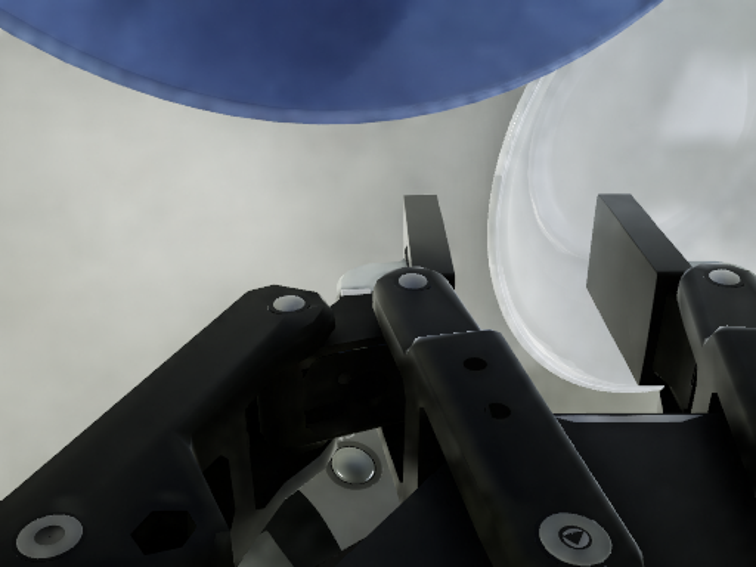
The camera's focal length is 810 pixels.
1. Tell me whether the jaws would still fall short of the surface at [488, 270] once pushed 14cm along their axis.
No
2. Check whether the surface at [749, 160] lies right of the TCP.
Yes
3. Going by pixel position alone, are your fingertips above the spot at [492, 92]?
No
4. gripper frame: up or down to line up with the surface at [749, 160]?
Down
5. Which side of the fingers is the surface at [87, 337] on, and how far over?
10.0cm left
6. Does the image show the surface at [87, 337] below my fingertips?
Yes
